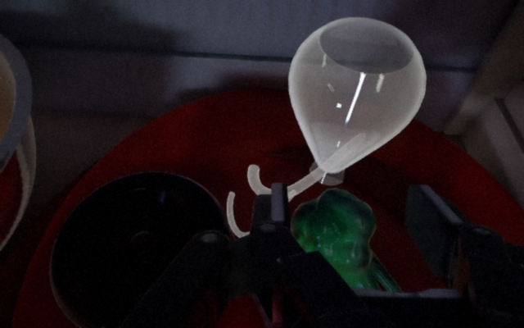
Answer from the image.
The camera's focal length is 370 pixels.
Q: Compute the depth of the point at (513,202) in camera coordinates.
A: 0.201 m.
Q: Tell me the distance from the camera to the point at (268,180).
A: 0.224 m.
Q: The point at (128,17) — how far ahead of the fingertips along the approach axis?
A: 0.069 m.
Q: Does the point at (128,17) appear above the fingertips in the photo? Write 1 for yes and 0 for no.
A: 1.
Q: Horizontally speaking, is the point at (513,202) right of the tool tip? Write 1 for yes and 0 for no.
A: 1
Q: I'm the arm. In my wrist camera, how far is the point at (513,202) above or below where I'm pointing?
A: 0.015 m down.
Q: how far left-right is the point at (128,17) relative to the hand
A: 0.112 m to the left.
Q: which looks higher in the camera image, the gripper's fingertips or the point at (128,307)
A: The gripper's fingertips.
